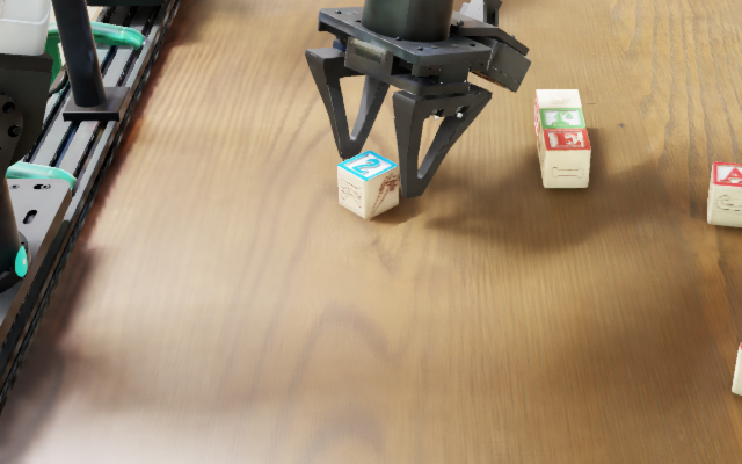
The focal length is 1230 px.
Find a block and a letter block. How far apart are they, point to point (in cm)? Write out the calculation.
Block: at (557, 120), depth ≈ 85.7 cm
Letter block: at (574, 154), depth ≈ 82.4 cm
Offset in the image plane ≈ 2.7 cm
Depth offset = 85.7 - 82.4 = 3.3 cm
Total distance = √(offset in the image plane² + depth offset²) = √(2.7² + 3.3²) = 4.3 cm
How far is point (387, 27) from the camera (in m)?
0.76
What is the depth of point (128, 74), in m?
0.98
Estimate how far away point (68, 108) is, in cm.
90.6
